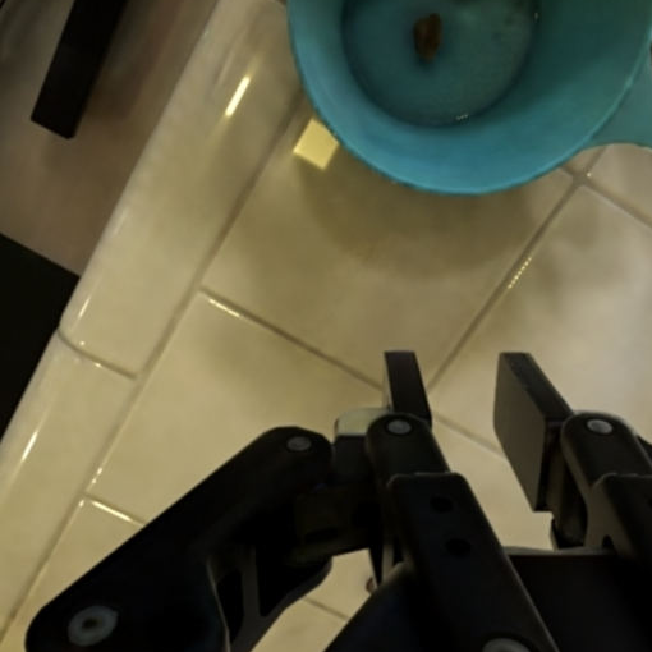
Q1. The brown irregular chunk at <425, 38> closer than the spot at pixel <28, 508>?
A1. yes

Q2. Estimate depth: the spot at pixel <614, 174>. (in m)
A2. approx. 0.253 meters

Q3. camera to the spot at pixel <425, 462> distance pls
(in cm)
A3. approx. 11.2 centimeters

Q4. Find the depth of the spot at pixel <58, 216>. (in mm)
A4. approx. 1195 millimeters

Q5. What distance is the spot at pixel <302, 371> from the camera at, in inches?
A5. approx. 11.1 inches

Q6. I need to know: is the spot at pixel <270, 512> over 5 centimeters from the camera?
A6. yes

